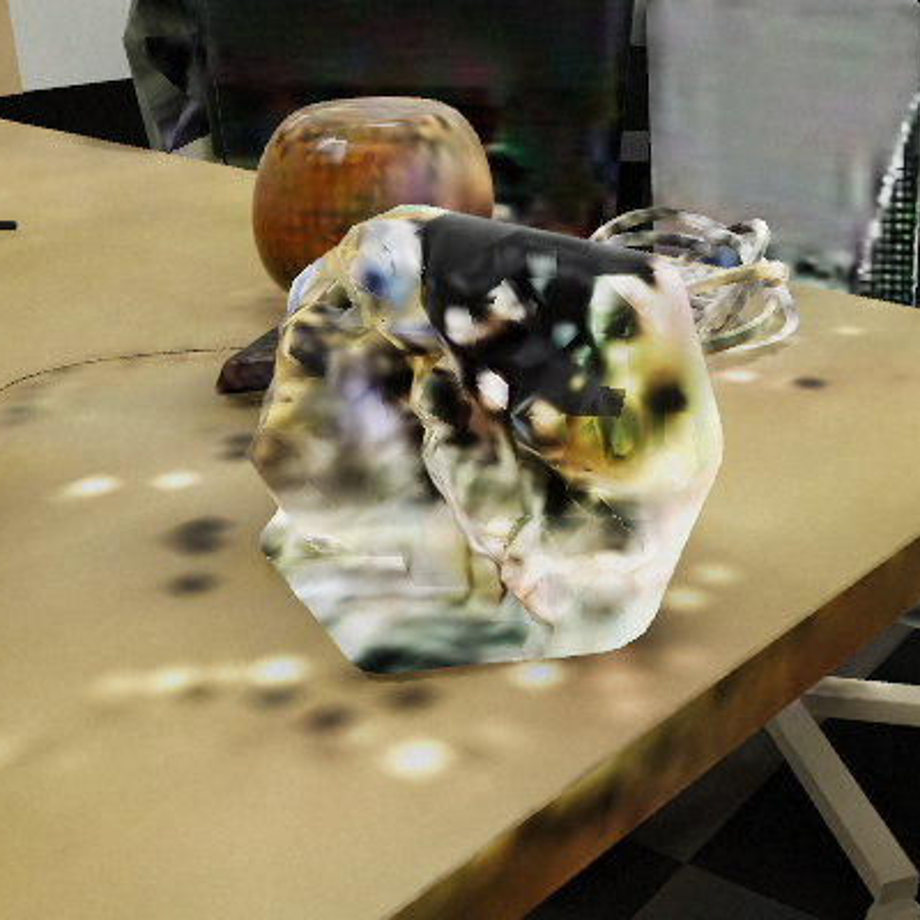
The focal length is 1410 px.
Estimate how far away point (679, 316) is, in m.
0.331
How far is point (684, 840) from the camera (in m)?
1.486
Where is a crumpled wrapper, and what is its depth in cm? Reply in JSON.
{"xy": [525, 405], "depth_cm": 31.8}
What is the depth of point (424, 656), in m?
0.358
